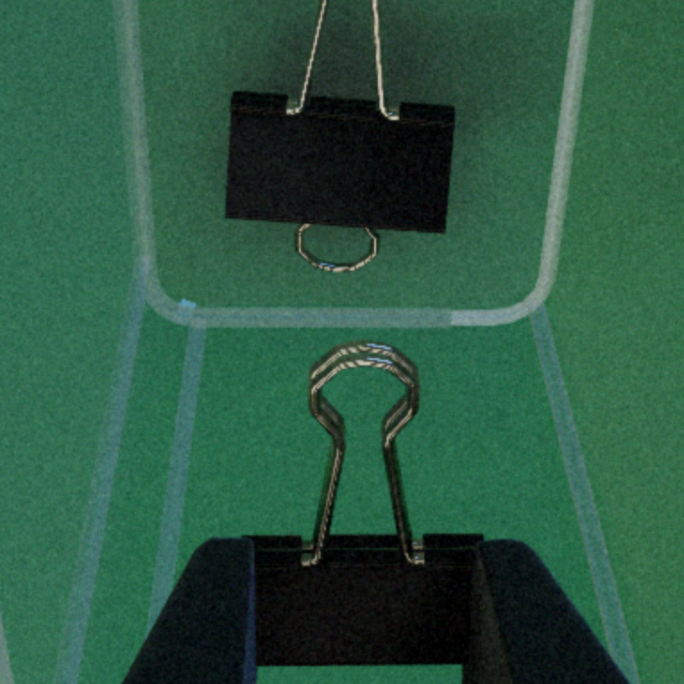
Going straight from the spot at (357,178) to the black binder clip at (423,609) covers 0.049m.
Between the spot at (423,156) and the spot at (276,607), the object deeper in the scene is the spot at (423,156).
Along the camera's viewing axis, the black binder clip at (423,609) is 0.097m out.
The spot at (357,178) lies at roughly 0.135m from the camera.
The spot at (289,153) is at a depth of 0.134m.
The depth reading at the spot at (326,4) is 0.129m.
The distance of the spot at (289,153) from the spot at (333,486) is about 0.049m.
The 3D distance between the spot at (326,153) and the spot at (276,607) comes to 0.050m.
